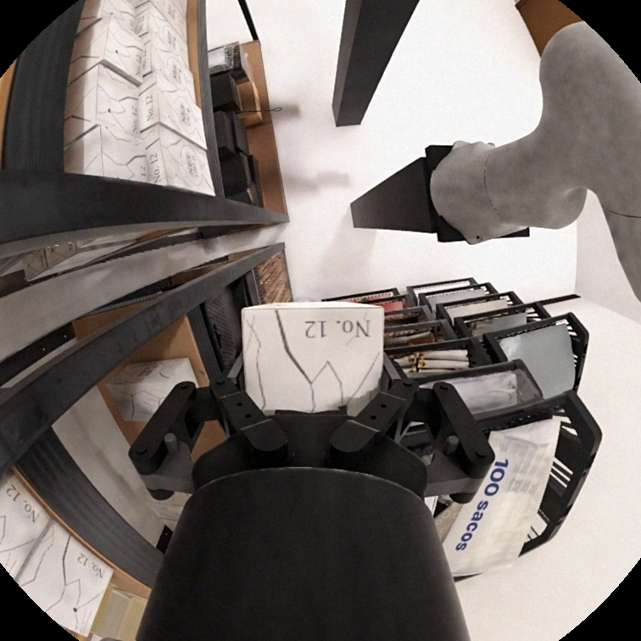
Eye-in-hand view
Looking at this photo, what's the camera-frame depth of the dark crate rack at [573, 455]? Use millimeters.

303 millimeters

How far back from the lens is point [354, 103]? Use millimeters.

972 millimeters

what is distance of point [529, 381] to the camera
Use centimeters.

46.1 centimeters

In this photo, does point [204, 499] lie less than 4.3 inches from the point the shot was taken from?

yes

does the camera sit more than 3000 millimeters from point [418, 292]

no

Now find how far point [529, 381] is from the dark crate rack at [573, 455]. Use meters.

0.194 meters

